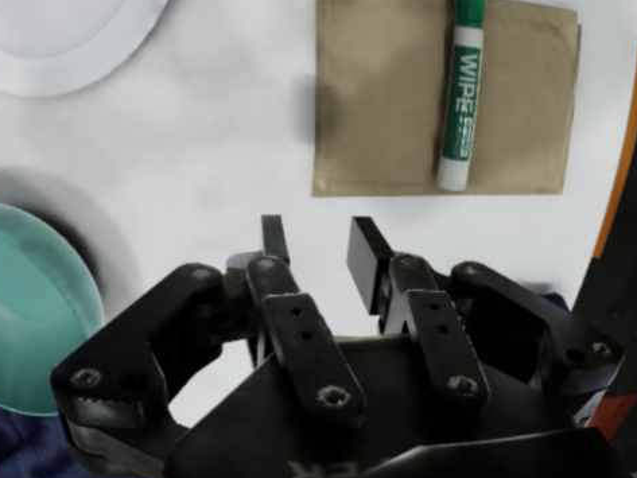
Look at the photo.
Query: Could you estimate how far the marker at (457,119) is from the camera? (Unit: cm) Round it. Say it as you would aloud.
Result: Twenty-four centimetres
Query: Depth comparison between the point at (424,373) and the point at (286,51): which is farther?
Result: The point at (286,51)
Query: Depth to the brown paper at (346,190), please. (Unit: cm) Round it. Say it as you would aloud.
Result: Twenty-eight centimetres
